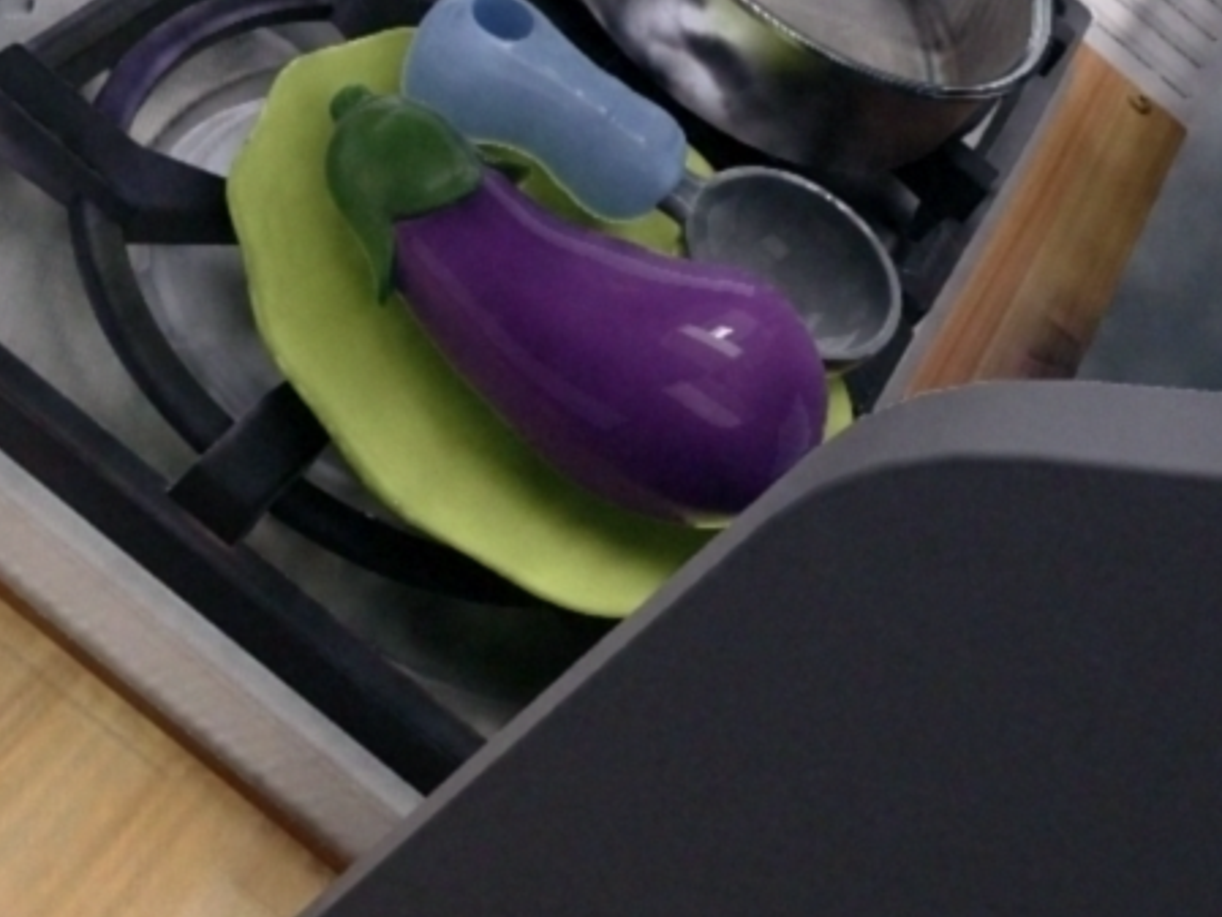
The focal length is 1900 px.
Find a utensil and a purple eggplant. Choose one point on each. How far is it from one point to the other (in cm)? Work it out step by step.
Utensil: pixel (523, 102), depth: about 27.0 cm
Purple eggplant: pixel (679, 355), depth: about 23.8 cm
Offset in the image plane: about 4.2 cm
Depth offset = 27.0 - 23.8 = 3.2 cm
Total distance = sqrt(offset in the image plane^2 + depth offset^2) = sqrt(4.2^2 + 3.2^2) = 5.3 cm
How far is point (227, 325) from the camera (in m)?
0.270
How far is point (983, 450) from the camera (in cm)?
13.5
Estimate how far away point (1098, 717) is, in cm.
14.3
